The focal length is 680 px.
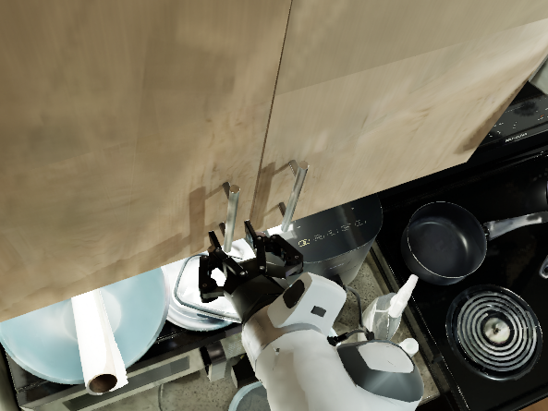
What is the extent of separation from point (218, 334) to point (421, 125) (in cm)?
59.6

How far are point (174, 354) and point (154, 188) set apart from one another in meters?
0.58

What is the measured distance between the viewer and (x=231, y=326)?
4.282 feet

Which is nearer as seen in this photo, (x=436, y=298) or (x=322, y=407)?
(x=322, y=407)

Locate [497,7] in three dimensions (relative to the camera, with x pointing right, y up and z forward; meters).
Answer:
(0.241, 0.213, 0.731)

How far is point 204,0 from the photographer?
1.743ft

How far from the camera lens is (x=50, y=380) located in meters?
1.10

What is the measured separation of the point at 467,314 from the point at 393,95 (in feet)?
3.03

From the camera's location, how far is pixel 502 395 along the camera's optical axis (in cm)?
153.6

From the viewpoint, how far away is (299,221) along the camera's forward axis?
140.1cm

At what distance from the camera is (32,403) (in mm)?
1212

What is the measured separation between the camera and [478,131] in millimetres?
1049

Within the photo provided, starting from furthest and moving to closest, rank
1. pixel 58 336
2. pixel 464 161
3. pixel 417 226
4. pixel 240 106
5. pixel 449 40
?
pixel 417 226, pixel 58 336, pixel 464 161, pixel 449 40, pixel 240 106

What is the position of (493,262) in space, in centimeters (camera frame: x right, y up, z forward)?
(54.2, -14.2, 167.7)

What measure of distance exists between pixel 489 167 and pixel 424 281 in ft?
1.24

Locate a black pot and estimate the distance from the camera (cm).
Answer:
[441,228], 168.5 cm

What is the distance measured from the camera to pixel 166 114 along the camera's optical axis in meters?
0.66

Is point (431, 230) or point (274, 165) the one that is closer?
point (274, 165)
